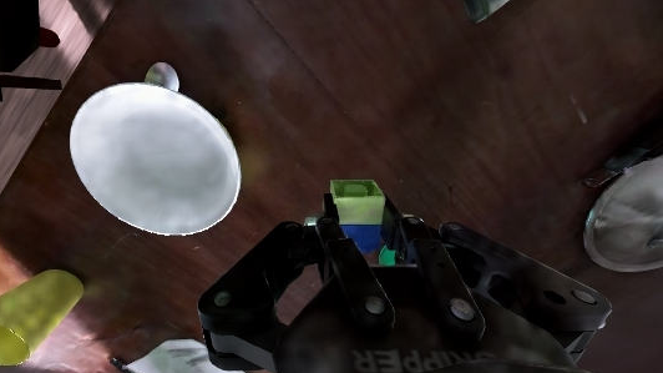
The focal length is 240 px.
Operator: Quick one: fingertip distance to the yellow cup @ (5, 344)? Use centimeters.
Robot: Approximately 45 centimeters.
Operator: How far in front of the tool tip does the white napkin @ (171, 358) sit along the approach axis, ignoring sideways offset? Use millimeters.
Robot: About 116 millimeters along the axis.
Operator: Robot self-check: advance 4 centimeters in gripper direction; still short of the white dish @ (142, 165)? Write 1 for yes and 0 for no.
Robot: 1
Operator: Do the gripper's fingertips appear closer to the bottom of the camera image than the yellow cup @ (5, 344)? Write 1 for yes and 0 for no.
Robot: 0.
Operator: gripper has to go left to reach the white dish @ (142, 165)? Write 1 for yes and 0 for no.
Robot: 1
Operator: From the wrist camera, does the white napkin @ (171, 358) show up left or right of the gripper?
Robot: Should be left.
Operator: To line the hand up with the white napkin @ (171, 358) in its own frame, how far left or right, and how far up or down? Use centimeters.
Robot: It's 26 centimeters left and 34 centimeters down.
